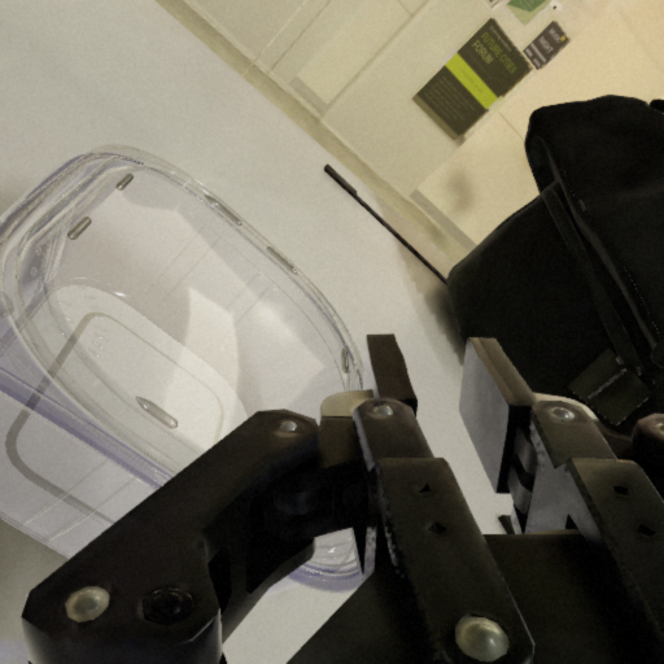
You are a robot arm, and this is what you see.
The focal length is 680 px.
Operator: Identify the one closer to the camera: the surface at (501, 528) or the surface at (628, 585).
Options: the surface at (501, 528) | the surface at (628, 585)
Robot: the surface at (628, 585)
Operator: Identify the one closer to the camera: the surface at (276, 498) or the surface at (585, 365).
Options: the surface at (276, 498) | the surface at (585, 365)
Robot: the surface at (276, 498)
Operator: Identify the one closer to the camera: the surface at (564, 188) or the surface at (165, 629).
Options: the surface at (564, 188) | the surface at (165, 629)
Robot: the surface at (165, 629)
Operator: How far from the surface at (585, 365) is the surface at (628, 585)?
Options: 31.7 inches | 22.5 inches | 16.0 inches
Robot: 22.5 inches
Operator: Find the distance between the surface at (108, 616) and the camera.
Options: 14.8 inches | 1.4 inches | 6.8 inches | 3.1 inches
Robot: 3.1 inches
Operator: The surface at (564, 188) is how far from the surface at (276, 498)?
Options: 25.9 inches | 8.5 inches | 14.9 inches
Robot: 25.9 inches
